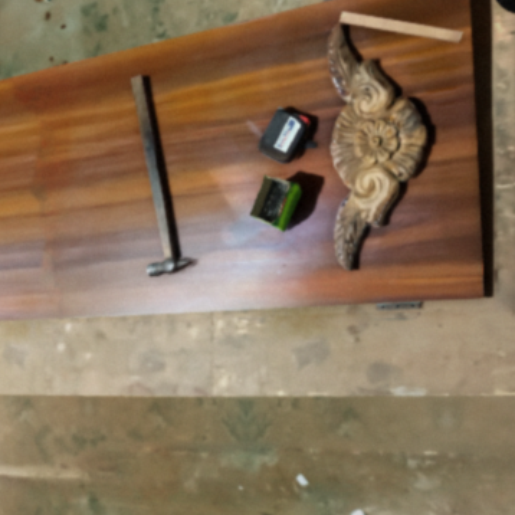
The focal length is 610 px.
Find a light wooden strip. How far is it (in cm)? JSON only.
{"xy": [402, 29], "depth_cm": 102.0}
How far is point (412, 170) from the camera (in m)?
1.00
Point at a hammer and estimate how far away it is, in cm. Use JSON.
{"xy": [176, 263], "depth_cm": 116.2}
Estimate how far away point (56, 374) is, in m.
1.32
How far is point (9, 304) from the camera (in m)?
1.35
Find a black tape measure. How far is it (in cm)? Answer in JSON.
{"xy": [292, 133], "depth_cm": 106.8}
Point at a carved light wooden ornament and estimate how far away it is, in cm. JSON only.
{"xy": [386, 160], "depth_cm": 101.6}
